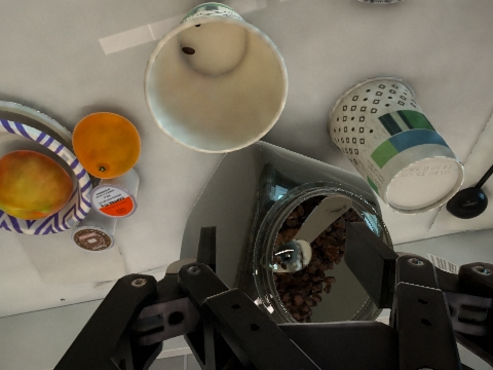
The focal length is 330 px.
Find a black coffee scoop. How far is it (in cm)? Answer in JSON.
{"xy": [463, 209], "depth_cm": 41.1}
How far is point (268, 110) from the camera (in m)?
0.229
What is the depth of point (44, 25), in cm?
28.5
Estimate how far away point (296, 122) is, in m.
0.351
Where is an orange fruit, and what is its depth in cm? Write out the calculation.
Location: (93, 148)
Edge pixels: (72, 145), (140, 145)
Size in pixels = 140 − 72 = 68 px
Physical size ≈ 6.1 cm
Distance from the camera = focal length × physical size ÷ size in pixels = 330 × 6.1 ÷ 68 = 29.6 cm
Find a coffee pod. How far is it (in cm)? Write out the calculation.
Location: (105, 199)
Edge pixels: (92, 206), (137, 190)
Size in pixels = √((137 − 92)² + (206 − 190)²) = 48 px
Physical size ≈ 5.0 cm
Distance from the camera = focal length × physical size ÷ size in pixels = 330 × 5.0 ÷ 48 = 34.4 cm
